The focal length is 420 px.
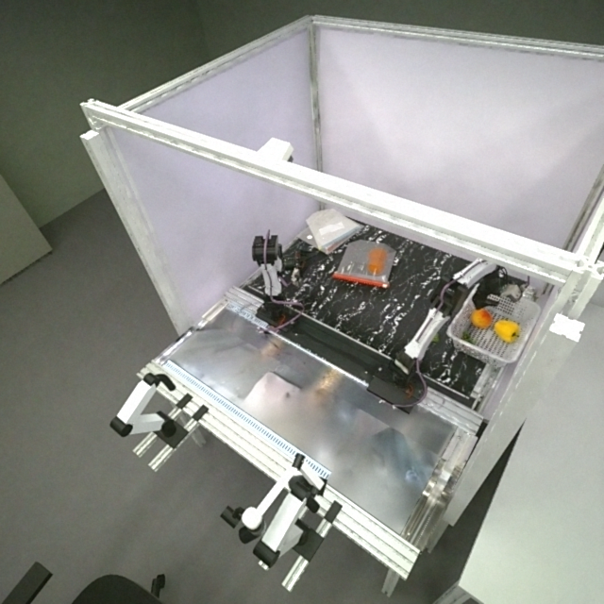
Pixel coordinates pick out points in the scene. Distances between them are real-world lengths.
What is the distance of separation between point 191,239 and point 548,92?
1.399 metres

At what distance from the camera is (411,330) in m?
1.814

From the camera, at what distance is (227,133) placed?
1.657 m

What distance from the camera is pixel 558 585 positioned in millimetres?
1196

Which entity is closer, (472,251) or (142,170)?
(472,251)

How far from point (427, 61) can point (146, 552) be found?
246.4 cm

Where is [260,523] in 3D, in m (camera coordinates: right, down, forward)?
(-0.095, 0.503, 0.963)

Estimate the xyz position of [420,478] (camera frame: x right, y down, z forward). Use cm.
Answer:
(39.3, 58.4, 140.6)

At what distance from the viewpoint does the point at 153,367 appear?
5.882 ft

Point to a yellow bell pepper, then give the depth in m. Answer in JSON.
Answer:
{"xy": [511, 333], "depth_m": 1.679}

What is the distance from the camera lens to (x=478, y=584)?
1.214m

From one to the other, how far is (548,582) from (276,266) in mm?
1379

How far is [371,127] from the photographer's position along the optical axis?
193.0 cm

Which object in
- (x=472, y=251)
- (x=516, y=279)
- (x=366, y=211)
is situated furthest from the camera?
(x=516, y=279)

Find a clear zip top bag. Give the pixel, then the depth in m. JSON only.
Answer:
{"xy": [351, 263], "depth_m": 2.018}

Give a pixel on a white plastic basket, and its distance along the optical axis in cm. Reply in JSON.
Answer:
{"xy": [534, 308], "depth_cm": 172.3}

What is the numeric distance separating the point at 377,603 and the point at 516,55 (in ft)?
7.191

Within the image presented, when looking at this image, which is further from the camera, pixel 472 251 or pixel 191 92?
pixel 191 92

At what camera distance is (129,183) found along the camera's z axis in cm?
140.2

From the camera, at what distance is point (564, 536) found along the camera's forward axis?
1.274 m
